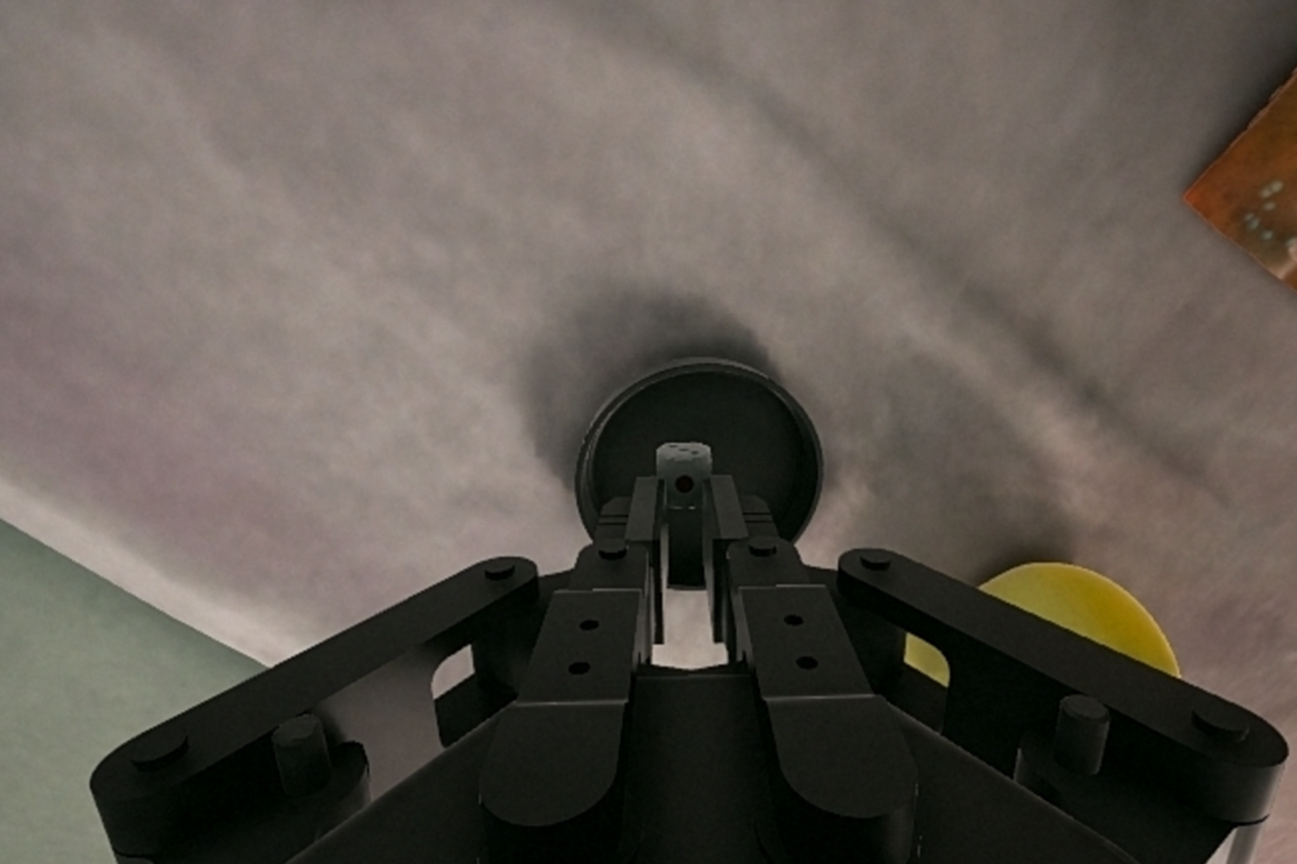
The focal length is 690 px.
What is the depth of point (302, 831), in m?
0.073
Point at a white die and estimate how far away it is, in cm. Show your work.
Location: (681, 465)
Opposite edges: (684, 442), (684, 508)
Size in pixels = 508 − 442 = 66 px
Actual size ≈ 1.5 cm
Distance from the camera = focal length × actual size ÷ size in pixels = 690 × 1.5 ÷ 66 = 15.7 cm
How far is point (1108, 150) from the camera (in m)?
0.213
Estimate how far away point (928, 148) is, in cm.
20.6
